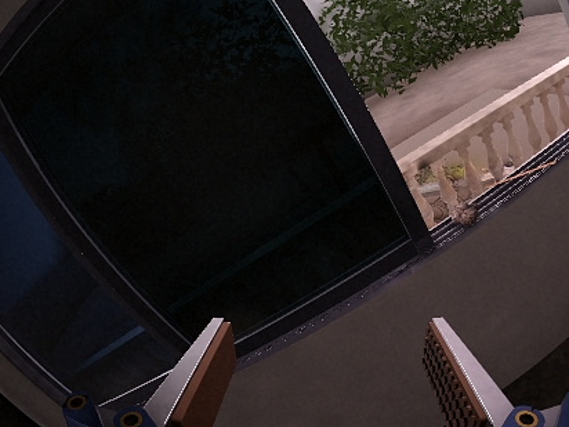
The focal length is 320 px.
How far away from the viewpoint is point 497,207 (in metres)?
0.78

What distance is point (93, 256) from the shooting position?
0.78m

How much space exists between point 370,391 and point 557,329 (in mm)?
952

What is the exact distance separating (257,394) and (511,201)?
1021mm

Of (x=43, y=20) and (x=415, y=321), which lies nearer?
(x=43, y=20)

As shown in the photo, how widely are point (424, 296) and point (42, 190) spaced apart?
1124mm

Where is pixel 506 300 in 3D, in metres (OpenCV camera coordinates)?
(0.773, 0.311, 0.916)

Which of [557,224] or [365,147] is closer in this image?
[365,147]

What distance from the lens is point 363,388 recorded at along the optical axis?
3.290 ft

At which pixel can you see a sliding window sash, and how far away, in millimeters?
[147,40], 612 millimeters

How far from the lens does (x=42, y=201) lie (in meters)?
0.74

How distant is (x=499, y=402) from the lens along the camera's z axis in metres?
0.06

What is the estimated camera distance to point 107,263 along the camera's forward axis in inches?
30.97

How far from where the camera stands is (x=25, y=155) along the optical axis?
665 millimetres

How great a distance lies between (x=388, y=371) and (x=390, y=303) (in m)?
0.31

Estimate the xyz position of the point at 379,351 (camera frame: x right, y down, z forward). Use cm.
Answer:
(29.4, 44.5, 93.6)

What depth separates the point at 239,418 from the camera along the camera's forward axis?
1.02 m

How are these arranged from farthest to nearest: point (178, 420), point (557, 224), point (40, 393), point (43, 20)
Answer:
point (40, 393)
point (557, 224)
point (43, 20)
point (178, 420)
